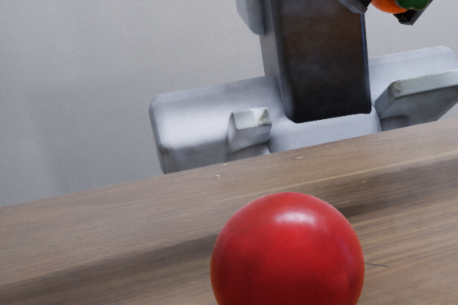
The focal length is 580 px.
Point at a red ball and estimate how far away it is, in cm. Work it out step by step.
Pixel: (311, 288)
Edges: (210, 269), (364, 269)
Span in pixels = 364 − 210 = 154 px
Actual span ≈ 7.3 cm
Depth = focal length × actual span ÷ span in pixels = 580 × 7.3 ÷ 154 = 27.5 cm
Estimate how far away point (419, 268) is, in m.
0.358
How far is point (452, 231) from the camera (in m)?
0.399
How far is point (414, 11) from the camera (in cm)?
47.6
